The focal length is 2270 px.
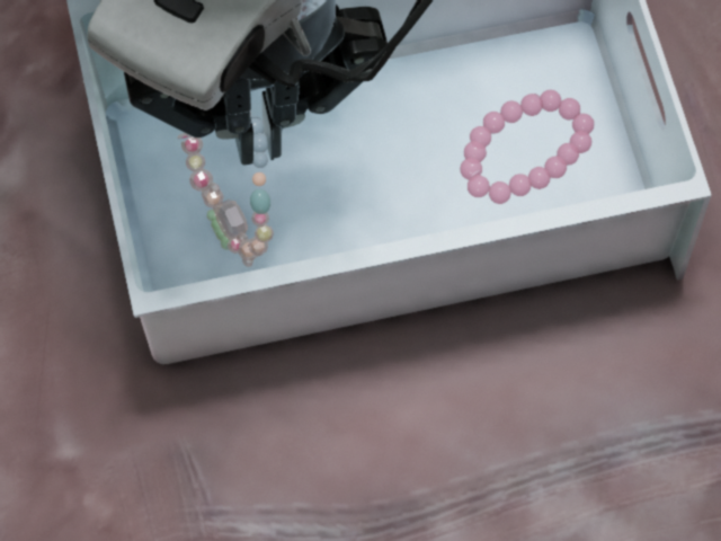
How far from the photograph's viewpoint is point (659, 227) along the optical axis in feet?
3.84

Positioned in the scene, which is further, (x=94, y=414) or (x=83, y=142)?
(x=83, y=142)

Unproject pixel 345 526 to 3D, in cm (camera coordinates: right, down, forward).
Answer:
(-0.8, 12.8, 113.5)

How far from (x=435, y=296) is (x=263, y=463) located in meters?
0.13

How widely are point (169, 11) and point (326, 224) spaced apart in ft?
0.88

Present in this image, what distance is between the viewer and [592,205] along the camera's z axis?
3.676ft

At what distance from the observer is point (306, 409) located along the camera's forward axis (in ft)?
3.81

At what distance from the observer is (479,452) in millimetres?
1153

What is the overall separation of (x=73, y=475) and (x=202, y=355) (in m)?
0.10

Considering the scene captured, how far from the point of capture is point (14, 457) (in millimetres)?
1148

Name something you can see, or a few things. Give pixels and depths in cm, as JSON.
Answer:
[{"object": "pink bead bracelet", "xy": [549, 170], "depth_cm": 122.2}, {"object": "colourful charm bracelet", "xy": [228, 218], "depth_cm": 119.1}]

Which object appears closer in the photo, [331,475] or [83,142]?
[331,475]

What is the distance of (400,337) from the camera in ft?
3.92

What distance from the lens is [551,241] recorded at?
1153mm

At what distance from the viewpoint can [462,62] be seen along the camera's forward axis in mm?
1262

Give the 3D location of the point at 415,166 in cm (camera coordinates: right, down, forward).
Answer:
(3.0, -5.7, 123.3)

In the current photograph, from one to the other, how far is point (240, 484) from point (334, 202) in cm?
17.5
